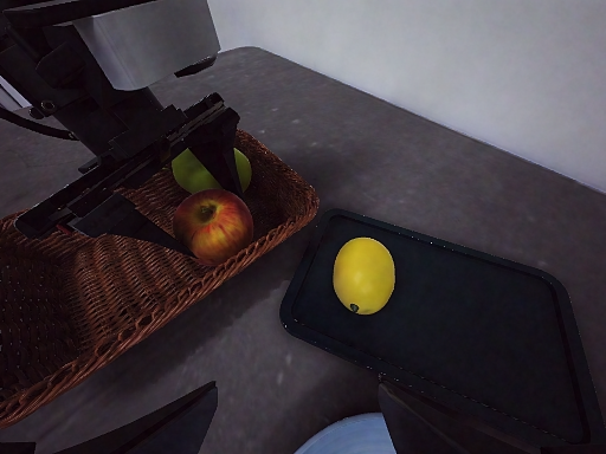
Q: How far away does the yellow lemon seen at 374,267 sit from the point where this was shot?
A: Roughly 18.5 centimetres
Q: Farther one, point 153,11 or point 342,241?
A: Point 342,241
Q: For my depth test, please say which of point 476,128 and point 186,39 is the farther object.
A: Point 476,128
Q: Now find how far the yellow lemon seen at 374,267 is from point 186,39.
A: Roughly 18.5 centimetres
